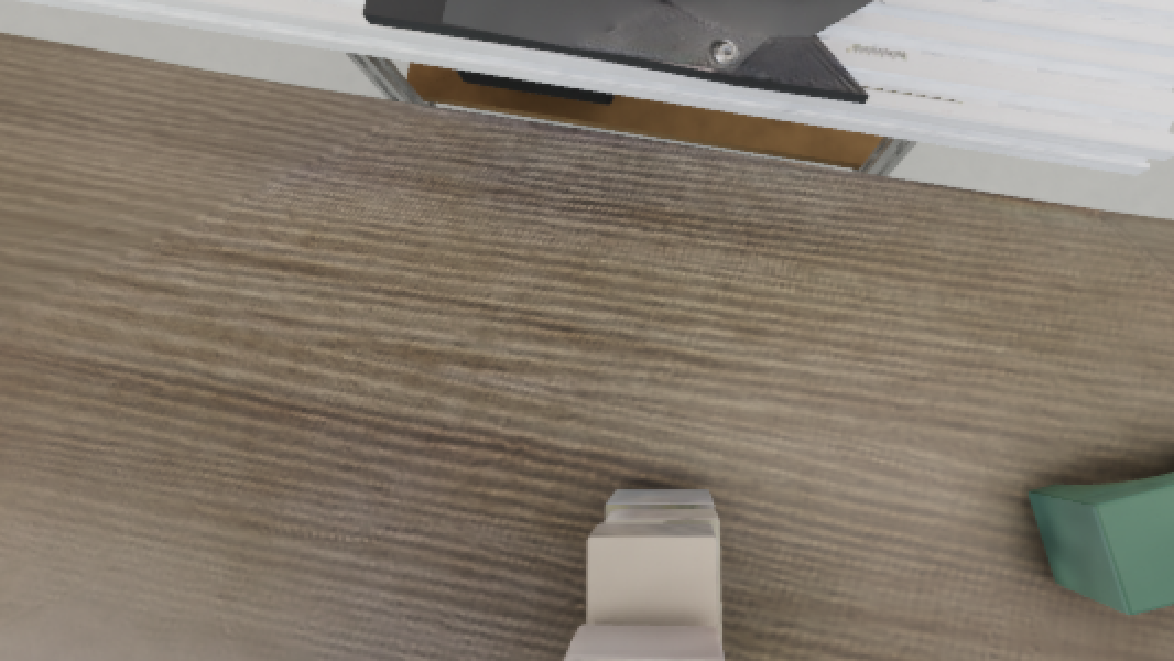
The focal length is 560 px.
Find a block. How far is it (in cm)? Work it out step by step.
Position in the image: (679, 578)
Edges: (585, 575), (717, 575)
Span in pixels = 717 - 585 = 132 px
True span ≈ 2.9 cm
Depth = focal length × true span / span in pixels = 560 × 2.9 / 132 = 12.3 cm
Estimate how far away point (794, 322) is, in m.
0.186
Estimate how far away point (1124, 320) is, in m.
0.184
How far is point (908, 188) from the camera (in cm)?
18.9
